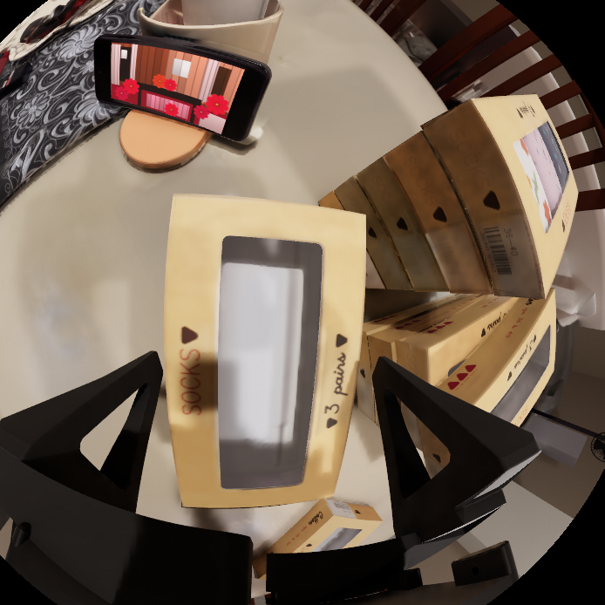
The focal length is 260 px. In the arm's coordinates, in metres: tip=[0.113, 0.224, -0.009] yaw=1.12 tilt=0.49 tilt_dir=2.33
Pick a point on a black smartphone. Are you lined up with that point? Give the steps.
Black smartphone: at (212, 101)
Going straight down, the gripper lands at: (263, 361)
Gap right in the picture ~ -0.038 m
Gap up in the picture ~ 0.185 m
Picture right, in the arm's axes = (cos(yaw), sin(yaw)) = (cos(1.12), sin(1.12)) = (0.436, 0.900)
Picture up, in the arm's axes = (-sin(yaw), cos(yaw)) = (-0.900, 0.436)
Move = gap right * picture right + gap up * picture up = -0.038 * (0.436, 0.900) + 0.185 * (-0.900, 0.436) = (-0.183, 0.046) m
Target = tip + move = (0.113, 0.224) + (-0.183, 0.046) = (-0.070, 0.270) m
Distance to move = sqrt((-0.183)**2 + 0.046**2) = 0.189 m
Lined up (within 0.02 m)? 0.189 >= 0.02, so no
